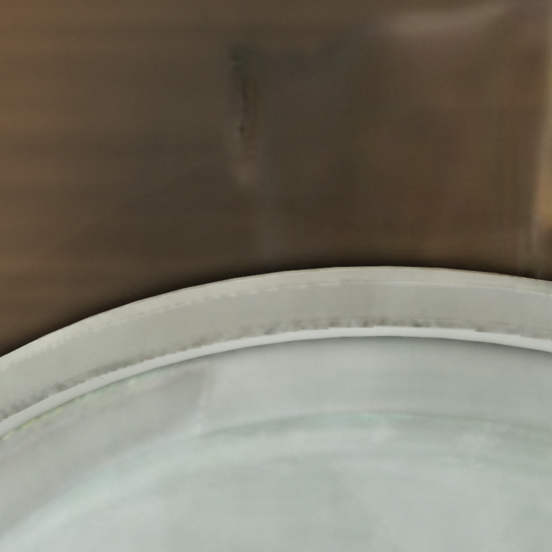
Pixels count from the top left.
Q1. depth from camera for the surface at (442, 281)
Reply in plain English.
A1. The distance between the lens and the surface at (442, 281) is 133 millimetres.

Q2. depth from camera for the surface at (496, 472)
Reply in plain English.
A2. The distance between the lens and the surface at (496, 472) is 143 millimetres.

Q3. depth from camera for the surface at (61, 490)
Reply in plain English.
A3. The distance between the lens and the surface at (61, 490) is 148 millimetres.

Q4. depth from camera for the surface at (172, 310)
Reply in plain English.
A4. The distance between the lens and the surface at (172, 310) is 134 millimetres.

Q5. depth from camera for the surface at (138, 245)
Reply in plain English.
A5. The distance between the lens and the surface at (138, 245) is 149 millimetres.

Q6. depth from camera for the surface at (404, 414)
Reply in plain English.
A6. The distance between the lens and the surface at (404, 414) is 145 millimetres.

